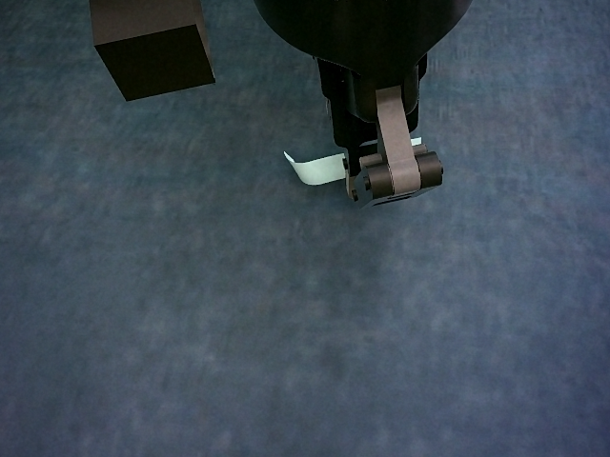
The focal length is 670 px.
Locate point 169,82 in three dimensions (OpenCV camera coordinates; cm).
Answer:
(-3.6, -3.9, 18.0)

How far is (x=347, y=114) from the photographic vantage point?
26.9 centimetres

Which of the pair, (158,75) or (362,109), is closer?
(158,75)

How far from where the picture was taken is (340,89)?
244mm

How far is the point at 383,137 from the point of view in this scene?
0.736 feet

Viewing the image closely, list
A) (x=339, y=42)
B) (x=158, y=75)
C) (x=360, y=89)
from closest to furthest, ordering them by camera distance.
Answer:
(x=158, y=75) → (x=339, y=42) → (x=360, y=89)

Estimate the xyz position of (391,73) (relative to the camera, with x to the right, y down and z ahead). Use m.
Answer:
(0.027, -0.049, 0.212)

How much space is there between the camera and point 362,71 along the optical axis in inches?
8.23

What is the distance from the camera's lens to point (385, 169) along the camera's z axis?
8.79 inches

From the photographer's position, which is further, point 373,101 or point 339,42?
point 373,101

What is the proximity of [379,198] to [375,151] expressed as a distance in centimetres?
5.8

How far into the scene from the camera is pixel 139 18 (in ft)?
0.533

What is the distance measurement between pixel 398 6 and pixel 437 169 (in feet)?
0.200

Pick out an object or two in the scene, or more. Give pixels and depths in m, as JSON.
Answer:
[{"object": "narrow pale paper strip", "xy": [321, 171], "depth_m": 0.351}]

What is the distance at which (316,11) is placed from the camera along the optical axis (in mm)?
187

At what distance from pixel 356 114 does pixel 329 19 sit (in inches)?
1.90

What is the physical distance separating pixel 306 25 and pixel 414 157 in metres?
0.059

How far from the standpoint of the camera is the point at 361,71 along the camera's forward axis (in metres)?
0.209
